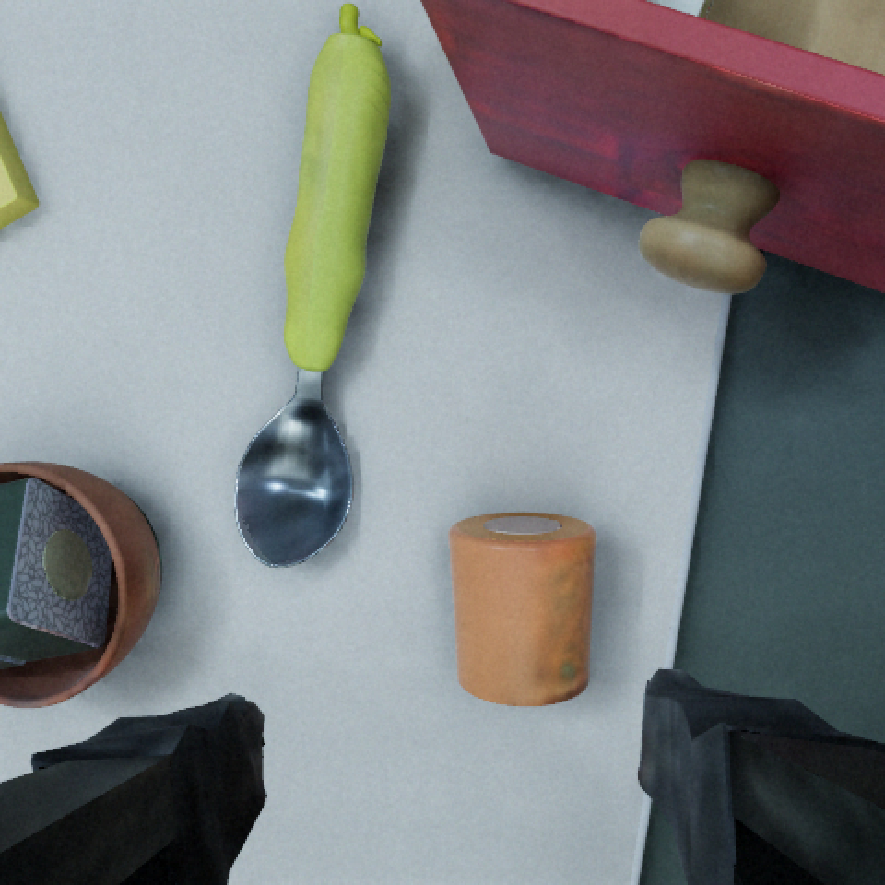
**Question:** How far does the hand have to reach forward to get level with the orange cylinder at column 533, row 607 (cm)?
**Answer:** Around 6.0 cm to go.

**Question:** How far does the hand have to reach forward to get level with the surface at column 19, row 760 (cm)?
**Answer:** Around 12.5 cm to go.

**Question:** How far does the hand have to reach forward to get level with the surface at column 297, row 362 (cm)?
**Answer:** Around 9.1 cm to go.

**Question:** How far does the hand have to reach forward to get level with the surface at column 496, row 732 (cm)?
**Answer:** Around 9.7 cm to go.

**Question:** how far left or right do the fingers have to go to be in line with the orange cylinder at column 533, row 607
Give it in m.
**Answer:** Probably 0.018 m right.

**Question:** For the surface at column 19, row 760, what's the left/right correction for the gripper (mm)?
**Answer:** Approximately 137 mm left.

